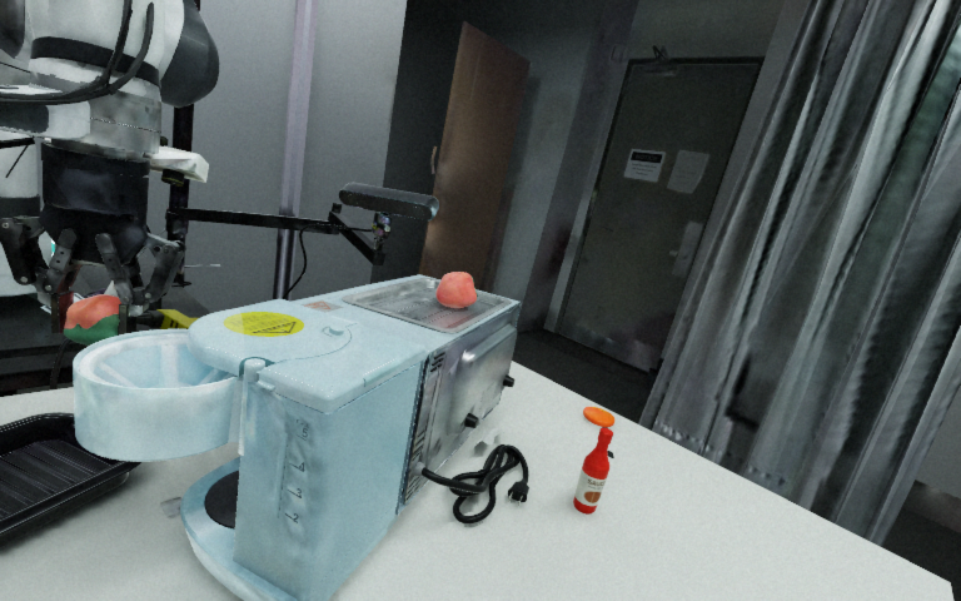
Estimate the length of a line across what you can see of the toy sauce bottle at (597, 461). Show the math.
True size ≈ 11.2 cm
Endpoints: (582, 513), (607, 428)
Apparent size = √((607 − 582)² + (513 − 428)²) = 89 px
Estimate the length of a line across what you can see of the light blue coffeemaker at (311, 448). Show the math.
True size ≈ 25.7 cm
Endpoints: (285, 300), (336, 590)
Apparent size = √((336 − 285)² + (590 − 300)²) = 294 px
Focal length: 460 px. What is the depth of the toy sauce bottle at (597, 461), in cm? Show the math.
Depth = focal length × true size / apparent size = 460 × 11.2 / 89 = 57.9 cm
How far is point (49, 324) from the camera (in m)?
0.71
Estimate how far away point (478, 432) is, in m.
0.71
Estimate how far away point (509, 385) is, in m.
0.68
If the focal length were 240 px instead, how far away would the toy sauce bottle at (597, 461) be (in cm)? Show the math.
Depth = focal length × true size / apparent size = 240 × 11.2 / 89 = 30.2 cm
